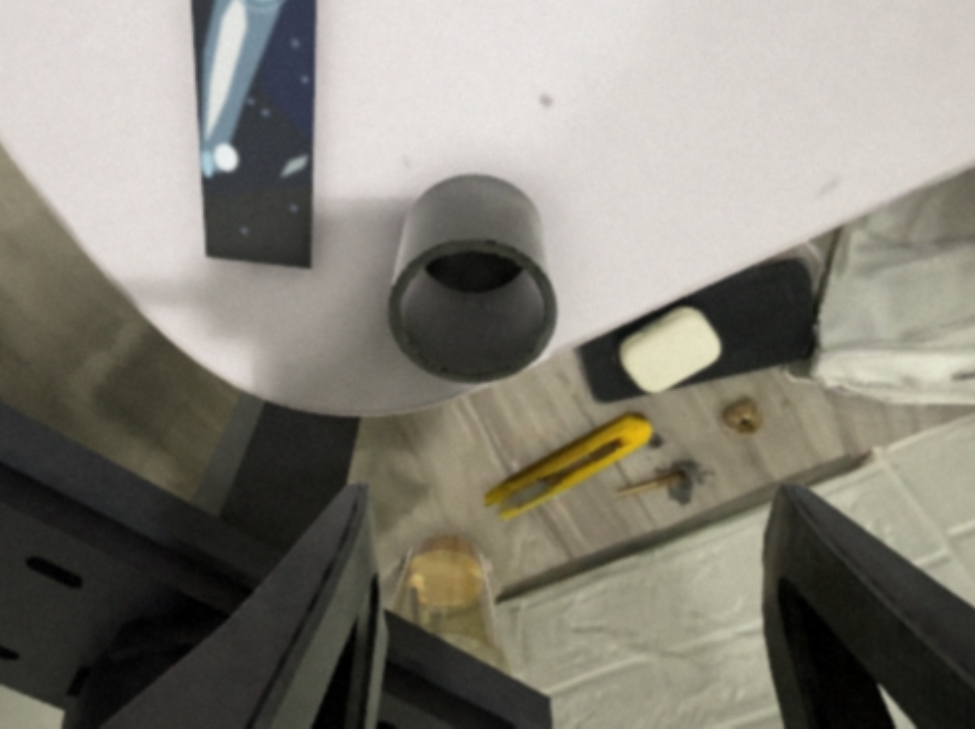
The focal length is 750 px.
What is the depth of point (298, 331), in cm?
19.1
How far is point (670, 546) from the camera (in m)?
0.571
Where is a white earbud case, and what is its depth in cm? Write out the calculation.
Location: (680, 341)
Edges: (628, 374), (710, 326)
Span in the image = √((710 − 628)² + (374 − 326)²) = 95 px
True span ≈ 5.9 cm
Depth = focal length × true span ÷ span in the image = 750 × 5.9 ÷ 95 = 46.6 cm
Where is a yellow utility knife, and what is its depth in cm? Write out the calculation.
Location: (623, 443)
Edges: (498, 504), (649, 420)
Span in the image = √((649 − 498)² + (504 − 420)²) = 173 px
True span ≈ 13.0 cm
Depth = focal length × true span ÷ span in the image = 750 × 13.0 ÷ 173 = 56.4 cm
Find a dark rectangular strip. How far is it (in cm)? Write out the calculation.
Location: (270, 82)
Edges: (195, 91), (314, 94)
Span in the image = √((314 − 195)² + (94 − 91)²) = 119 px
True span ≈ 2.5 cm
Depth = focal length × true span ÷ span in the image = 750 × 2.5 ÷ 119 = 15.8 cm
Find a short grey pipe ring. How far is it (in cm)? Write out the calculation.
Location: (497, 331)
Edges: (473, 173), (473, 384)
Span in the image = 384 − 173 = 211 px
True span ≈ 4.7 cm
Depth = focal length × true span ÷ span in the image = 750 × 4.7 ÷ 211 = 16.7 cm
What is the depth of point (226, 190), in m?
0.169
